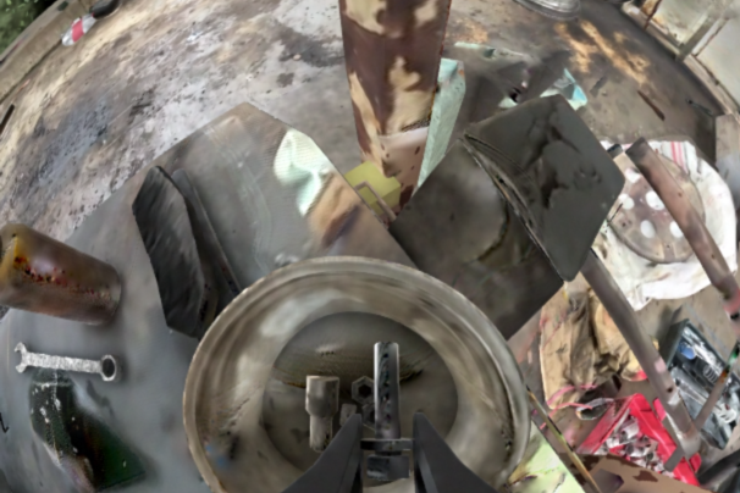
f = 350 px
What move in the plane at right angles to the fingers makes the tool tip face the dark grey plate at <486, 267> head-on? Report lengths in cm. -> 5.8 cm to the right, then 1.8 cm up
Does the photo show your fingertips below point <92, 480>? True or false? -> False
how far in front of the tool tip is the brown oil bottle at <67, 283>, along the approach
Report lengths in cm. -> Approx. 5.7 cm
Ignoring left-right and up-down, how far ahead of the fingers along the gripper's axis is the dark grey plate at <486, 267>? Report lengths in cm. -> Approx. 10.2 cm
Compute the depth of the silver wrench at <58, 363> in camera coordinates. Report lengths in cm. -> Approx. 17.6 cm
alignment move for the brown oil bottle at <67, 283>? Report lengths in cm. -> 19.2 cm to the left, then 2.7 cm up
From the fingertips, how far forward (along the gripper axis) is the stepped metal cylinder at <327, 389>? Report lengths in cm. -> Approx. 3.1 cm
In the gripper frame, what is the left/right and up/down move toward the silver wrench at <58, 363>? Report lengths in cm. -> 25.9 cm to the left, then 4.4 cm down
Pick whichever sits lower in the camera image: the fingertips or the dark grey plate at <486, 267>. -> The fingertips
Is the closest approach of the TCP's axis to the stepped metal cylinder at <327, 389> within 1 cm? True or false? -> False
